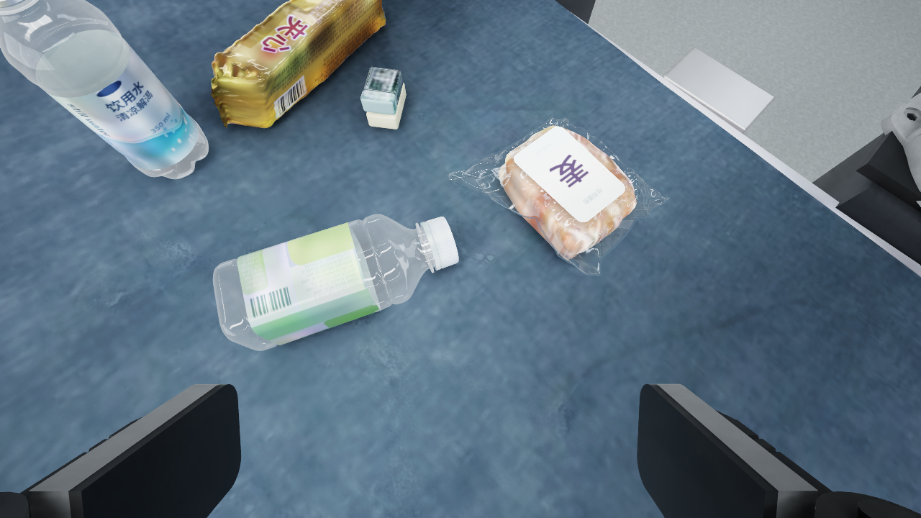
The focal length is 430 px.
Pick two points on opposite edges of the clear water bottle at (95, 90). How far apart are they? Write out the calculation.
Real span ≈ 5.7 cm
Endpoints: (75, 116), (131, 47)
Span in pixels = sqrt((131 - 75)^2 + (116 - 47)^2) = 89 px
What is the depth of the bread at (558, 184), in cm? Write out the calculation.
Real span ≈ 8.2 cm
Endpoints: (531, 225), (593, 135)
Span in pixels = sqrt((593 - 531)^2 + (225 - 135)^2) = 109 px
Depth = focal length * real span / span in pixels = 430 * 8.2 / 109 = 32.3 cm
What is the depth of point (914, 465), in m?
0.281
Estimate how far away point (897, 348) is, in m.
0.309
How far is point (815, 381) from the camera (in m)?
0.300
